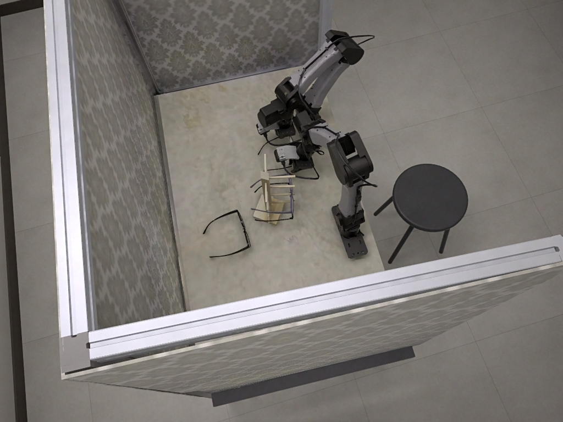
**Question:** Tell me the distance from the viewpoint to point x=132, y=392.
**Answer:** 2.18 m.

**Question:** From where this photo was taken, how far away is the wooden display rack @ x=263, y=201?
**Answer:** 1.70 m.

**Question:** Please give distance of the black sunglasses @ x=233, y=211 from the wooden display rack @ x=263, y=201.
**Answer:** 0.12 m.

